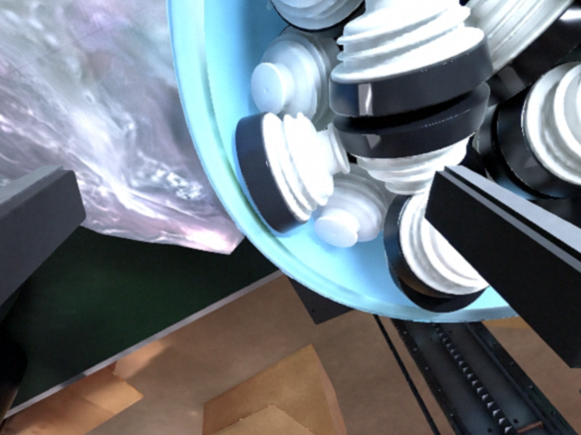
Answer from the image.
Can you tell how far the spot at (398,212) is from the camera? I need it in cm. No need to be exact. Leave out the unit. 21
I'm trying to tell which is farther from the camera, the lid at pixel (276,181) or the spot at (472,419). spot at (472,419)
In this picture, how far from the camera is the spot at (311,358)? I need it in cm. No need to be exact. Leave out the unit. 153
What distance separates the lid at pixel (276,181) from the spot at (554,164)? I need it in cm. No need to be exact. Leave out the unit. 15
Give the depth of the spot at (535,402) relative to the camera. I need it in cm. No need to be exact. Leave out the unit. 51
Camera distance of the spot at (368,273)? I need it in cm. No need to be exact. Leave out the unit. 27
